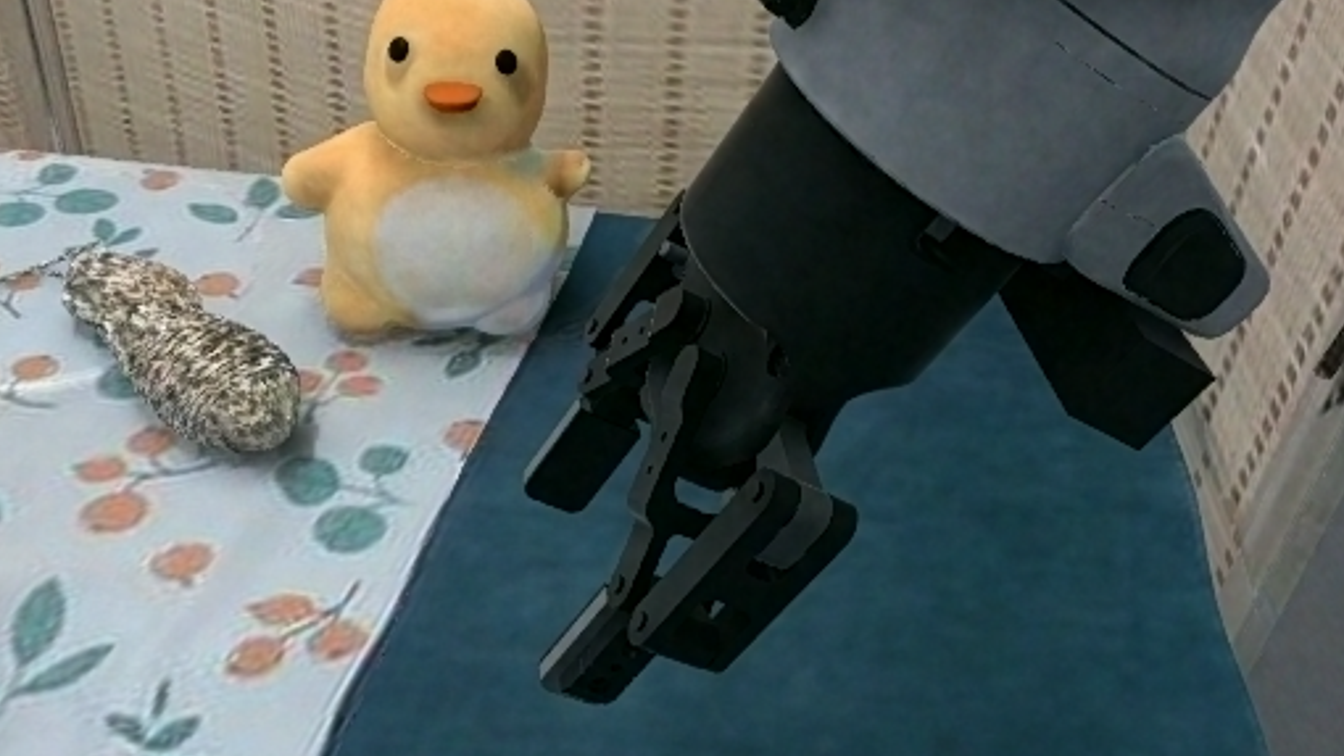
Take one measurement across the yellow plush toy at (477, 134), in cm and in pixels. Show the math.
Physical size ≈ 18.1 cm
Edges: (358, 334), (542, 25)
Size in pixels = √((542 − 358)² + (334 − 25)²) = 360 px
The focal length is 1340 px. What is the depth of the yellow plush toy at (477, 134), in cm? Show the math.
Distance from the camera = focal length × physical size ÷ size in pixels = 1340 × 18.1 ÷ 360 = 67.4 cm
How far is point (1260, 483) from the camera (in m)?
0.69
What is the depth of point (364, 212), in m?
0.66
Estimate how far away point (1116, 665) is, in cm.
55.0
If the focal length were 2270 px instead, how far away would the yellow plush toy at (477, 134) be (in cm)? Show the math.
Distance from the camera = focal length × physical size ÷ size in pixels = 2270 × 18.1 ÷ 360 = 114.1 cm
